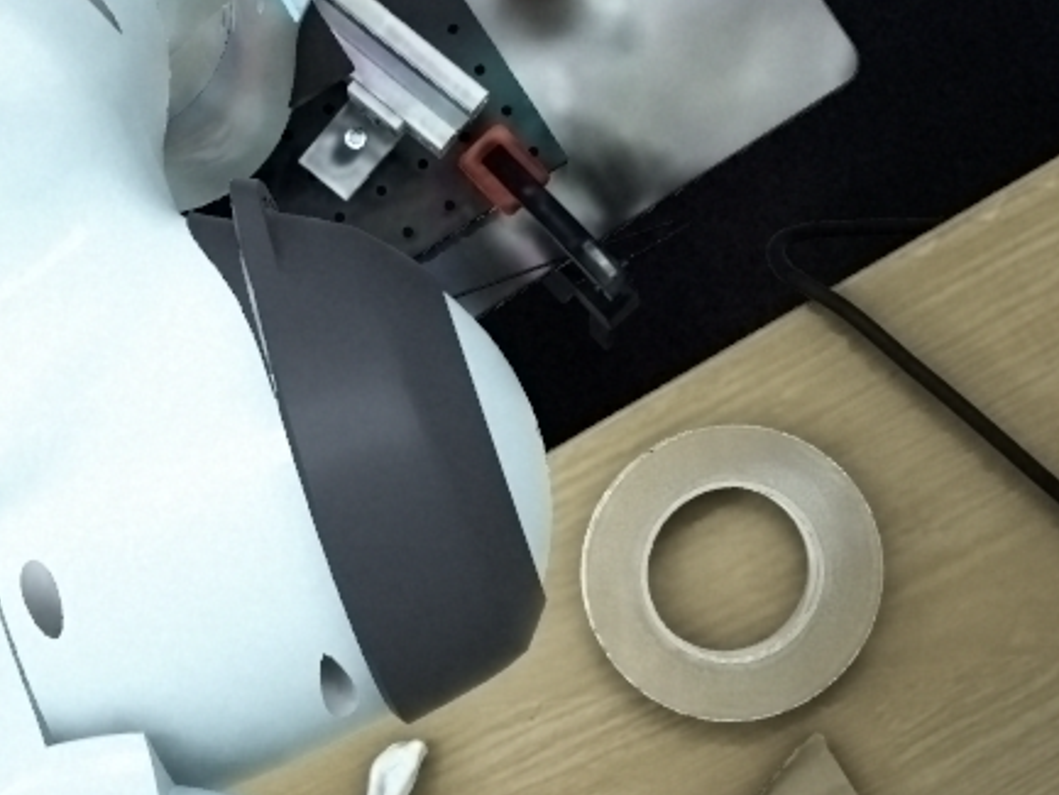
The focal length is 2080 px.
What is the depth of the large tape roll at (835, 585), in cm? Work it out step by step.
True size ≈ 13.1 cm
Opposite edges: (582, 573), (882, 573)
Size in the image = 882 - 582 = 300 px
Depth = focal length × true size / size in the image = 2080 × 13.1 / 300 = 90.8 cm
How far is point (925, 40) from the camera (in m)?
1.769
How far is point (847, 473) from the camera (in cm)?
95.2
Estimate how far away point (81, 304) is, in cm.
43.5
